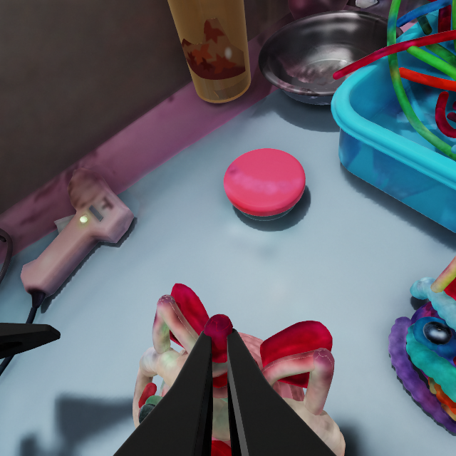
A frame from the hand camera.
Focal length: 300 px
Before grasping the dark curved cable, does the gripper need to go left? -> yes
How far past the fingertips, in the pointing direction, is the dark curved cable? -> approximately 19 cm
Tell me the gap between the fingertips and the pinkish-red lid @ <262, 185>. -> approximately 17 cm
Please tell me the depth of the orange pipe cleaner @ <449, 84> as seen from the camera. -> approximately 24 cm
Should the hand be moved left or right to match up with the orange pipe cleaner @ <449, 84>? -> right
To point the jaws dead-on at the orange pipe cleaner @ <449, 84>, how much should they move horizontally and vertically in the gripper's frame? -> 19 cm right; 9 cm up
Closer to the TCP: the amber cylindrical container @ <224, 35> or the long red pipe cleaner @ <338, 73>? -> the long red pipe cleaner
